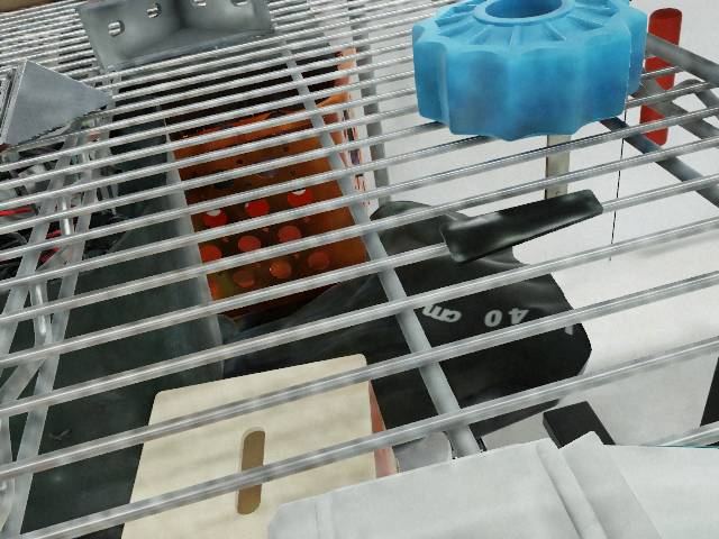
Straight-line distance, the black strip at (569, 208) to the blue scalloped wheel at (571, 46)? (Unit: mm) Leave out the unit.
55

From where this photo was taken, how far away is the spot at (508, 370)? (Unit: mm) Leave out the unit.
550

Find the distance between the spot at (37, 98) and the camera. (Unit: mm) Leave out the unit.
280

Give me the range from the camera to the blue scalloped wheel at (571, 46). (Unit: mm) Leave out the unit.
201

